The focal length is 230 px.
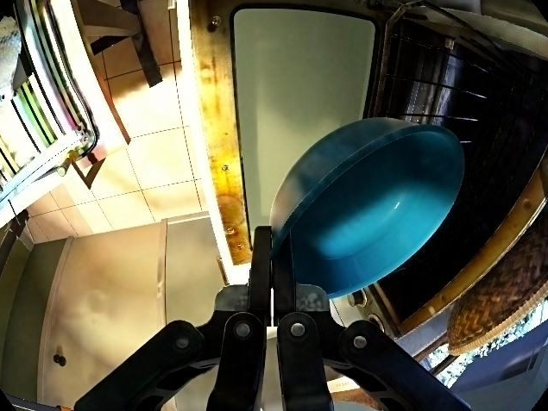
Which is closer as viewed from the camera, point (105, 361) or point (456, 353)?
point (456, 353)

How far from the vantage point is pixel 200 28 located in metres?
0.126

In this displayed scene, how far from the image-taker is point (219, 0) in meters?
0.114

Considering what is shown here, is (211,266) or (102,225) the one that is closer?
(211,266)

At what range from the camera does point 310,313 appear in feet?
0.223

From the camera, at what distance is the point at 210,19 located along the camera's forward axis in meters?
0.123

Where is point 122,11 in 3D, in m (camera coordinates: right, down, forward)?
(-0.487, -0.623, 0.417)

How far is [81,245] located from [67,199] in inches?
14.97

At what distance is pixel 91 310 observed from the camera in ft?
3.012

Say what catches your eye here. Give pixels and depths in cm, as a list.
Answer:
- teal bowl (396,189): 13.5 cm

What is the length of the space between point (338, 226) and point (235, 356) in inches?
4.29

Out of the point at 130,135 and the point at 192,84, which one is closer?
the point at 192,84

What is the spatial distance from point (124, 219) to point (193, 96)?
150.5cm

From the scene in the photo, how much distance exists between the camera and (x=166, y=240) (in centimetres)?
133.3

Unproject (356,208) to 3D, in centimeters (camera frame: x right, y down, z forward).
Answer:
(5.2, 0.2, 13.7)

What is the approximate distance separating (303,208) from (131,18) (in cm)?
97.0

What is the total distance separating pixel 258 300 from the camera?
0.226ft

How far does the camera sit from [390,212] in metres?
0.145
